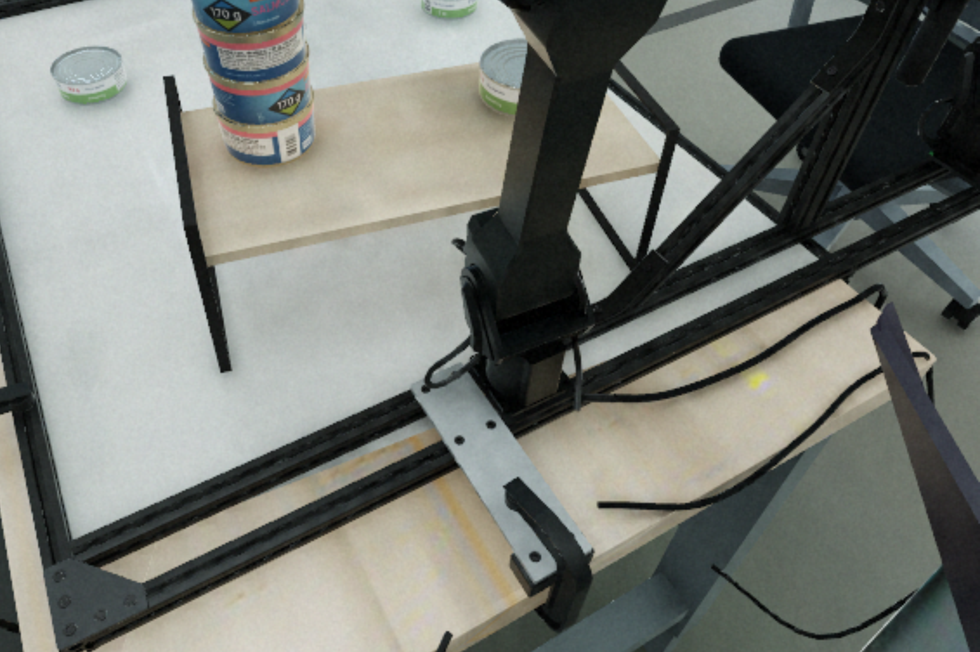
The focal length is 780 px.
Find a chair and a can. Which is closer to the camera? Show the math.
Chair: at (757, 66), depth ≈ 163.2 cm
Can: at (87, 87), depth ≈ 95.3 cm
Depths: 95.3 < 163.2
Closer to the camera: can
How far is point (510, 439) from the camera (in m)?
0.621
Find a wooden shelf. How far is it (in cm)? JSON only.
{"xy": [436, 153], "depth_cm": 68.7}
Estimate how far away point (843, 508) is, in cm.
145.3
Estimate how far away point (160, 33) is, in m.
1.094
